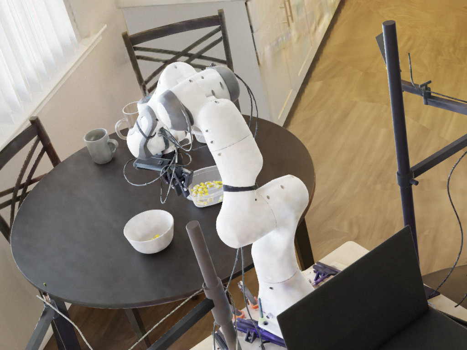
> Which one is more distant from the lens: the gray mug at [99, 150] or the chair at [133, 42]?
the chair
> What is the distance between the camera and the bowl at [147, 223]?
9.6 ft
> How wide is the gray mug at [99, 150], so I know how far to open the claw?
0.3 ft
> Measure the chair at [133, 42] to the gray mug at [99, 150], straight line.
2.7 ft
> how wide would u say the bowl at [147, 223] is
0.5 ft
